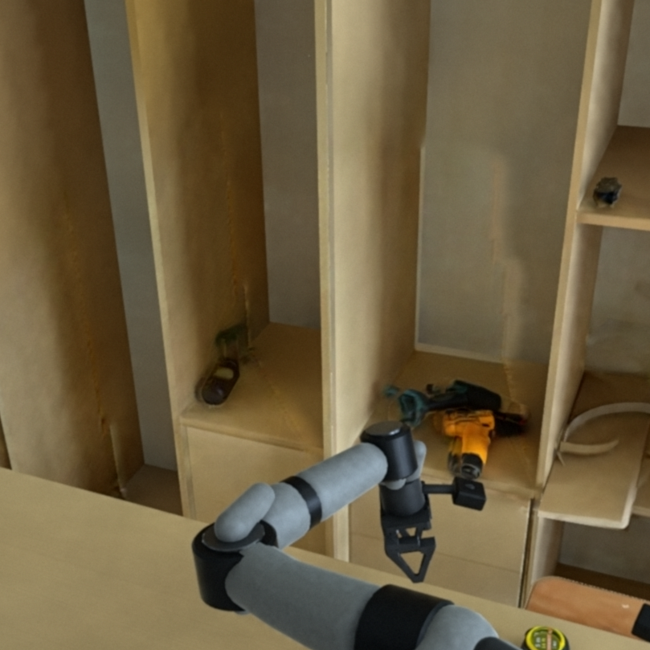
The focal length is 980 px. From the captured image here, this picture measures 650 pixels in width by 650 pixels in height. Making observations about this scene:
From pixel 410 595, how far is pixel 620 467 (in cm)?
114.2

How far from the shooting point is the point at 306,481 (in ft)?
3.583

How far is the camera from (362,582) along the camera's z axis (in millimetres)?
882

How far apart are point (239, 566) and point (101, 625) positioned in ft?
1.875

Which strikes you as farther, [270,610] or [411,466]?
[411,466]

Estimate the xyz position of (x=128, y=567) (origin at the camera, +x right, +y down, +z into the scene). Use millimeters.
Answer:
(-311, 384, 1528)

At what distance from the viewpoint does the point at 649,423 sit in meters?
2.004

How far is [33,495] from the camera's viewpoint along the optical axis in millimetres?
1691

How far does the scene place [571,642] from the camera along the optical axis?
1.391m

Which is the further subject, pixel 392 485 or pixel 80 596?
pixel 80 596

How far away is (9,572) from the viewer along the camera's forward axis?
1.518 meters

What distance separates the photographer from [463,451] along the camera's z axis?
1894 millimetres

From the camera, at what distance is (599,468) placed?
1.880 metres

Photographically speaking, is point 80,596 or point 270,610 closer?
point 270,610

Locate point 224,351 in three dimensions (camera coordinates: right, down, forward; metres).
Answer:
(-0.227, 0.060, 2.208)

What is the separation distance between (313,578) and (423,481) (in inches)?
19.76

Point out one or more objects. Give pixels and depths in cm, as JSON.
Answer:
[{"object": "cordless drill", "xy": [458, 390], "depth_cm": 207.0}]

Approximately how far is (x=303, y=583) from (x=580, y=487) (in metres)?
1.060
